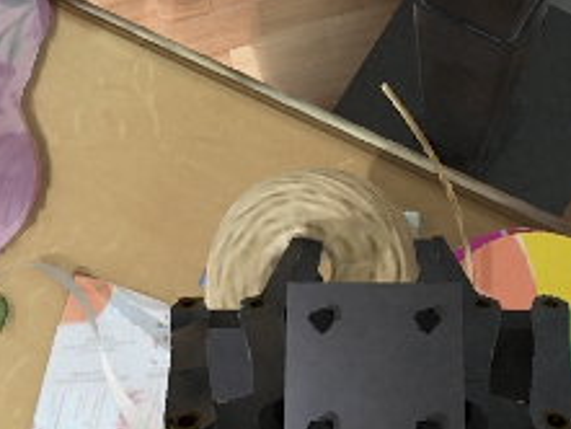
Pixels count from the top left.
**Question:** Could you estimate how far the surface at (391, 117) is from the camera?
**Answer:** ~117.5 cm.

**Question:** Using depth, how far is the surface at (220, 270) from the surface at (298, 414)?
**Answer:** ~13.7 cm.

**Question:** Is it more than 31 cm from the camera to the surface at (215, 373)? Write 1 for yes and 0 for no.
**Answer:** 0

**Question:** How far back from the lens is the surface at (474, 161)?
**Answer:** ~109.6 cm.

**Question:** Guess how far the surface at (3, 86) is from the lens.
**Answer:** ~48.4 cm.

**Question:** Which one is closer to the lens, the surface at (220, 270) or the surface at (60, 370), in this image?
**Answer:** The surface at (220, 270).

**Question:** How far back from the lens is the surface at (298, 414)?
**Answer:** ~8.1 cm.

